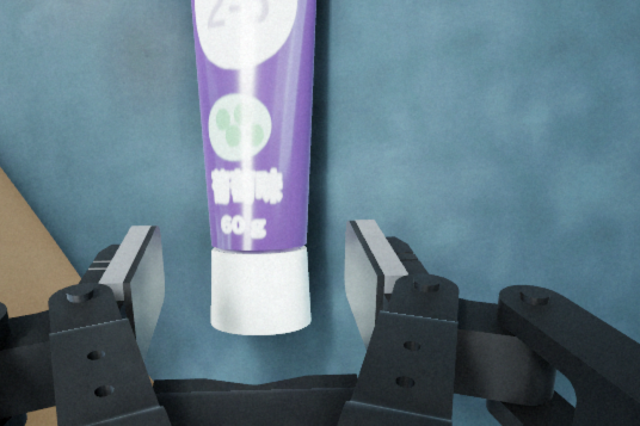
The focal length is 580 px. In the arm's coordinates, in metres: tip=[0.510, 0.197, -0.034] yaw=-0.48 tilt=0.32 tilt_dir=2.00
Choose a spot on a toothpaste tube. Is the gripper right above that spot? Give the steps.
Toothpaste tube: at (245, 44)
Where the gripper would land: (276, 241)
Gap right in the image ≈ -0.010 m
Gap up in the image ≈ 0.061 m
Image right, in the arm's axes = (cos(yaw), sin(yaw)) = (cos(-0.48), sin(-0.48)) = (0.887, -0.462)
Image up, in the arm's axes = (-sin(yaw), cos(yaw)) = (0.462, 0.887)
Move = gap right · image right + gap up · image up = -0.010 · (0.887, -0.462) + 0.061 · (0.462, 0.887) = (0.019, 0.059) m
Target = tip + move = (0.510, 0.197) + (0.019, 0.059) = (0.529, 0.256) m
Distance to move = √(0.019² + 0.059²) = 0.062 m
Lined up (within 0.02 m)? 0.062 ≥ 0.02, so no
